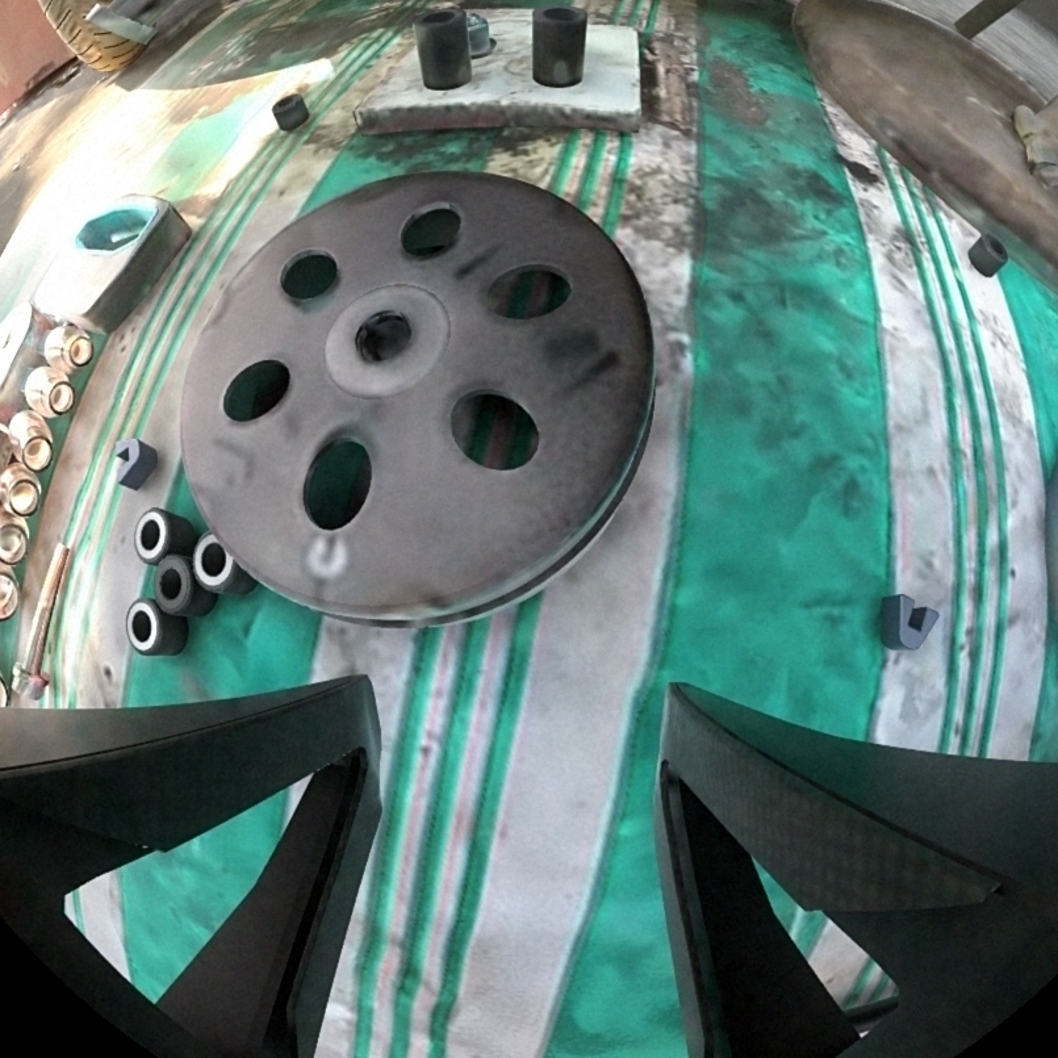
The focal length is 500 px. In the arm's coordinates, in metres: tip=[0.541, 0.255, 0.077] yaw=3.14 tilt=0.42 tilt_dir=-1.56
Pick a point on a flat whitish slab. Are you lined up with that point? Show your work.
Flat whitish slab: at (401, 97)
Where the gripper would land: (533, 676)
Error right in the image ≈ -0.065 m
Error up in the image ≈ 0.237 m
Image right, in the arm's axes = (cos(yaw), sin(yaw)) = (cos(3.14), sin(3.14)) = (-1.000, 0.002)
Image up, in the arm's axes = (-sin(yaw), cos(yaw)) = (-0.002, -1.000)
Move = error right · image right + error up · image up = -0.065 · (-1.000, 0.002) + 0.237 · (-0.002, -1.000) = (0.065, -0.237) m
Target = tip + move = (0.541, 0.255) + (0.065, -0.237) = (0.606, 0.018) m
Length of the move = √(0.065² + (-0.237)²) = 0.246 m
Lined up (within 0.02 m)? 0.246 ≥ 0.02, so no
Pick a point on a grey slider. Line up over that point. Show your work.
Grey slider: at (915, 624)
Where the gripper would land: (533, 676)
Error right in the image ≈ 0.116 m
Error up in the image ≈ 0.005 m
Image right, in the arm's axes = (cos(yaw), sin(yaw)) = (cos(3.14), sin(3.14)) = (-1.000, 0.002)
Image up, in the arm's axes = (-sin(yaw), cos(yaw)) = (-0.002, -1.000)
Move = error right · image right + error up · image up = 0.116 · (-1.000, 0.002) + 0.005 · (-0.002, -1.000) = (-0.116, -0.005) m
Target = tip + move = (0.541, 0.255) + (-0.116, -0.005) = (0.425, 0.250) m
Length of the move = √((-0.116)² + (-0.005)²) = 0.116 m
Lined up to begin with (within 0.02 m)? 0.116 ≥ 0.02, so no
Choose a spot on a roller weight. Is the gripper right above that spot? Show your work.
Roller weight: at (145, 631)
Where the gripper would land: (533, 676)
Error right in the image ≈ -0.128 m
Error up in the image ≈ 0.000 m
Image right, in the arm's axes = (cos(yaw), sin(yaw)) = (cos(3.14), sin(3.14)) = (-1.000, 0.002)
Image up, in the arm's axes = (-sin(yaw), cos(yaw)) = (-0.002, -1.000)
Move = error right · image right + error up · image up = -0.128 · (-1.000, 0.002) + 0.000 · (-0.002, -1.000) = (0.128, 0.000) m
Target = tip + move = (0.541, 0.255) + (0.128, 0.000) = (0.669, 0.255) m
Length of the move = √(0.128² + 0.000²) = 0.128 m
Lined up (within 0.02 m)? 0.128 ≥ 0.02, so no
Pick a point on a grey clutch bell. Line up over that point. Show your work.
Grey clutch bell: at (389, 383)
Where the gripper would land: (533, 676)
Error right in the image ≈ -0.032 m
Error up in the image ≈ 0.068 m
Image right, in the arm's axes = (cos(yaw), sin(yaw)) = (cos(3.14), sin(3.14)) = (-1.000, 0.002)
Image up, in the arm's axes = (-sin(yaw), cos(yaw)) = (-0.002, -1.000)
Move = error right · image right + error up · image up = -0.032 · (-1.000, 0.002) + 0.068 · (-0.002, -1.000) = (0.032, -0.068) m
Target = tip + move = (0.541, 0.255) + (0.032, -0.068) = (0.573, 0.187) m
Length of the move = √(0.032² + (-0.068)²) = 0.075 m
Lined up to begin with (within 0.02 m)? 0.075 ≥ 0.02, so no
